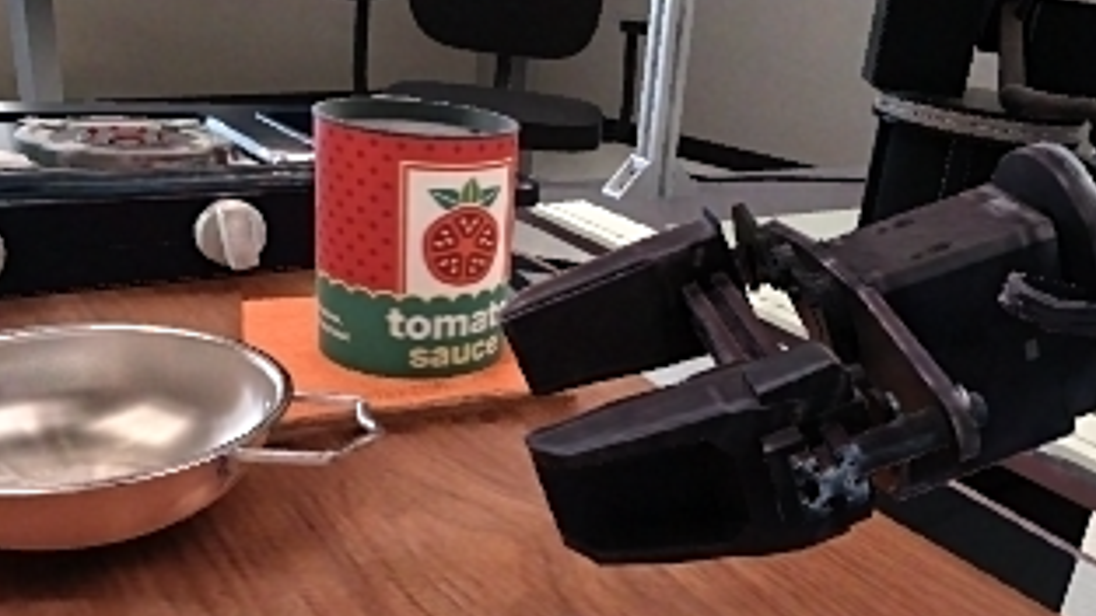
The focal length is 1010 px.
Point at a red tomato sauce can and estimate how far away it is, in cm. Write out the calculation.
Location: (421, 257)
Edge pixels: (316, 238), (511, 238)
Span in pixels = 511 - 316 = 195 px
True span ≈ 6.2 cm
Depth = focal length · true span / span in pixels = 1010 · 6.2 / 195 = 32.1 cm
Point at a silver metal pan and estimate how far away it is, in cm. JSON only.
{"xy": [106, 456], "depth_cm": 27.6}
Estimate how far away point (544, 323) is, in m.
0.210
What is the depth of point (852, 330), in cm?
18.5
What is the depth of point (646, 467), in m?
0.163
